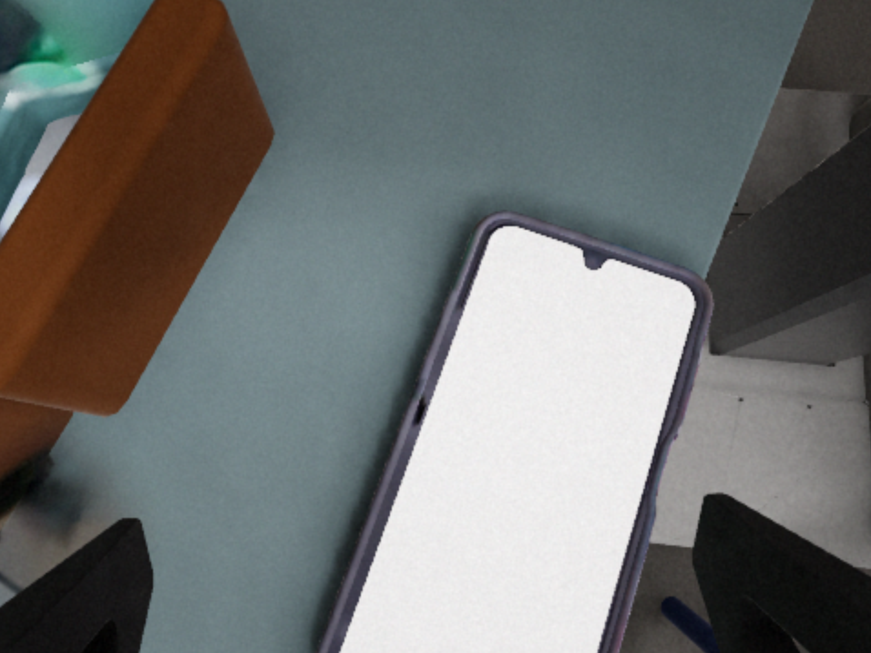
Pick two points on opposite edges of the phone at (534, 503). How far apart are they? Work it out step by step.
True size ≈ 7.9 cm
Opposite edges: (388, 456), (650, 540)
Size in pixels = √((650 - 388)² + (540 - 456)²) = 275 px
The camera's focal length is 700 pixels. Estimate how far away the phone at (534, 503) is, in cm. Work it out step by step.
Distance from the camera = focal length × true size / size in pixels = 700 × 7.9 / 275 = 20.1 cm
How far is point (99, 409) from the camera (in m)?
0.219
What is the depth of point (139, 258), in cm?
20.0
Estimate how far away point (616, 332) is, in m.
0.220
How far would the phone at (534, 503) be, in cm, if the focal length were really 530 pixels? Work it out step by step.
Distance from the camera = focal length × true size / size in pixels = 530 × 7.9 / 275 = 15.2 cm
